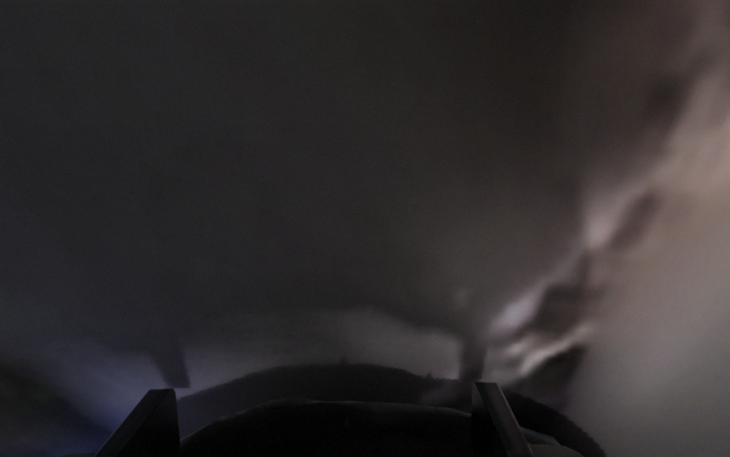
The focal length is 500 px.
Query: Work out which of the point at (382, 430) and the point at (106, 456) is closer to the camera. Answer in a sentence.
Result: Between the point at (382, 430) and the point at (106, 456), the one closer to the camera is the point at (106, 456).
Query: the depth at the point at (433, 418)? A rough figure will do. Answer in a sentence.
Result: The camera sees the point at (433, 418) at a depth of 15 cm.
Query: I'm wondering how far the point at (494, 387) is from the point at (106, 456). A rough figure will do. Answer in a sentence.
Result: The point at (106, 456) and the point at (494, 387) are 10 cm apart.
